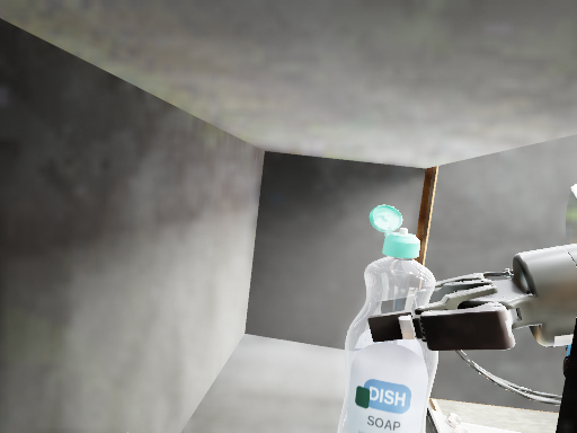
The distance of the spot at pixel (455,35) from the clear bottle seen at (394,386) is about 0.302m.
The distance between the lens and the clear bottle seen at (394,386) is 0.342m.
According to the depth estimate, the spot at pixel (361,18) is 0.114m from the camera.
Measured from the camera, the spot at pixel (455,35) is 0.118m away.
